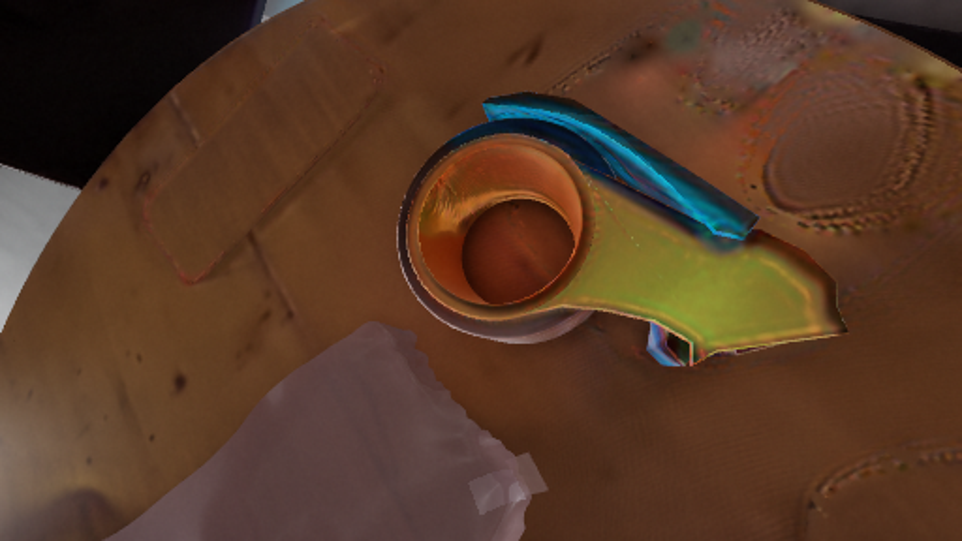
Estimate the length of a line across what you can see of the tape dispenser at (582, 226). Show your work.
Real size ≈ 15.1 cm
Edge pixels: (402, 201), (815, 259)
Size in pixels = √((815 - 402)² + (259 - 201)²) = 417 px
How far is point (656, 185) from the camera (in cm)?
15.2
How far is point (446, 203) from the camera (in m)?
0.19
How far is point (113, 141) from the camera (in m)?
0.46
